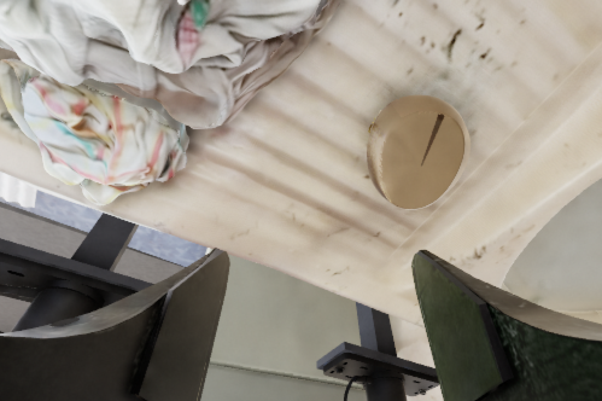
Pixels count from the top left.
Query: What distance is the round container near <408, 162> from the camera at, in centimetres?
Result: 25.4 cm
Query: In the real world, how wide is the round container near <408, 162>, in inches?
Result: 3.3 in
